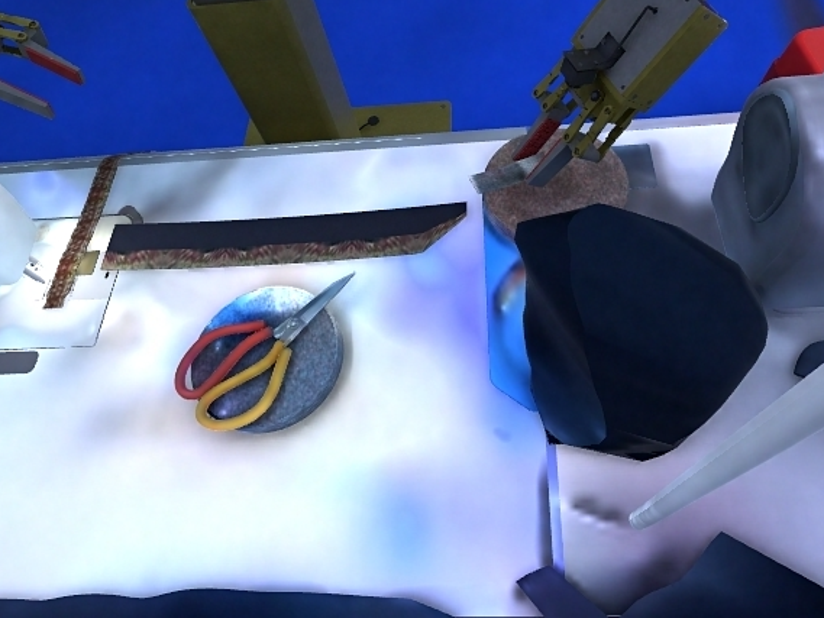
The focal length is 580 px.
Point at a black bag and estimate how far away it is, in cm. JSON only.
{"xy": [649, 320], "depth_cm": 42.3}
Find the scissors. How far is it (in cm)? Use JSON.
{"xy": [215, 387], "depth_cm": 56.2}
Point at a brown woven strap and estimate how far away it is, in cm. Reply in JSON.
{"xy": [64, 278], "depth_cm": 68.0}
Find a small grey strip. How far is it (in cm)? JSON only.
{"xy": [516, 172], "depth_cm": 59.5}
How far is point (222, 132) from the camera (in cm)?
181.6
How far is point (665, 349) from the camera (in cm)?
42.8
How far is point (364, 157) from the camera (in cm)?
72.9
